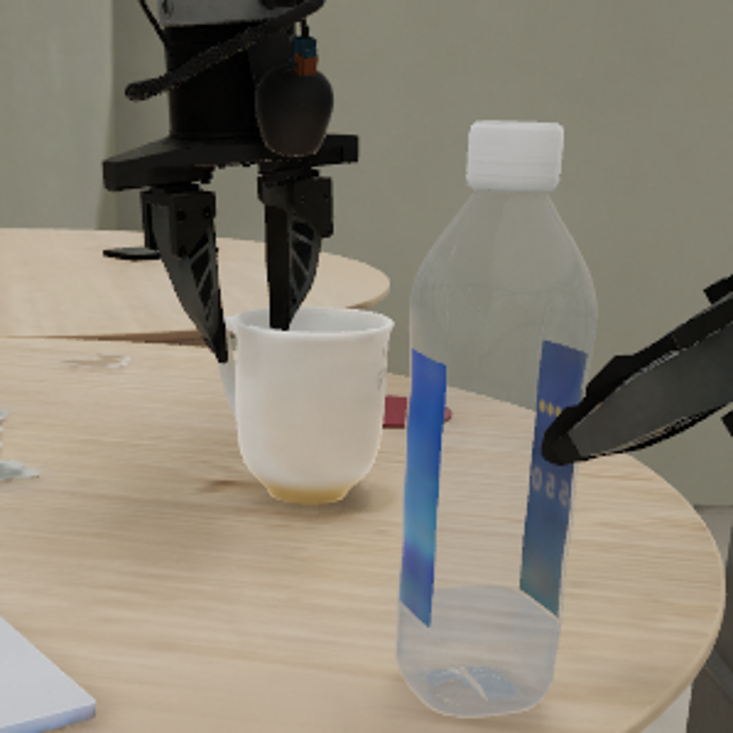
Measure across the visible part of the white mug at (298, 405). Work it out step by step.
Actual size ≈ 12.4 cm
Opposite edges: (288, 502), (310, 306)
Size in pixels = sqrt((310 - 288)^2 + (502 - 306)^2) = 197 px
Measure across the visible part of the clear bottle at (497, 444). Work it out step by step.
Actual size ≈ 19.7 cm
Opposite edges: (485, 715), (509, 186)
Size in pixels = sqrt((509 - 485)^2 + (715 - 186)^2) = 530 px
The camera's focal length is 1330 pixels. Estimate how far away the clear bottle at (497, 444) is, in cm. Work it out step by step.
Depth = focal length * actual size / size in pixels = 1330 * 19.7 / 530 = 49.4 cm
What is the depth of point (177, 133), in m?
0.693
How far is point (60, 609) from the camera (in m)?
0.624
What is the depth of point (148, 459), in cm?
86.9
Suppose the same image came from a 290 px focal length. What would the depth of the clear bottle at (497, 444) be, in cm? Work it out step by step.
Depth = focal length * actual size / size in pixels = 290 * 19.7 / 530 = 10.8 cm
